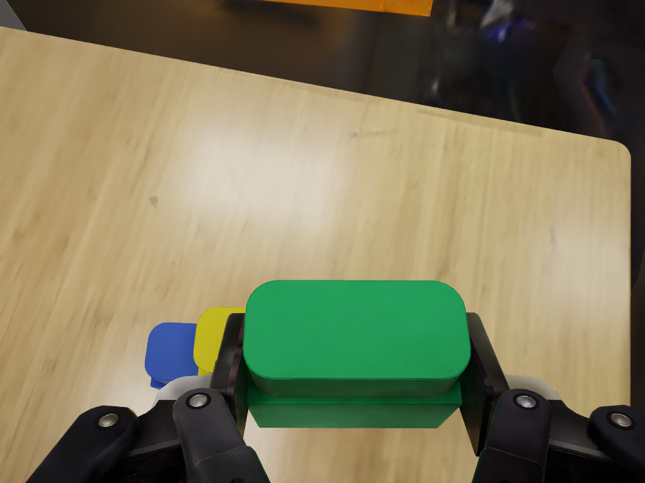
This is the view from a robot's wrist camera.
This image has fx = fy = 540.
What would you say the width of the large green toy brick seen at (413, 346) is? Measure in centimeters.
About 5.9 cm
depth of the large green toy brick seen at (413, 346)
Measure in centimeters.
About 14.1 cm
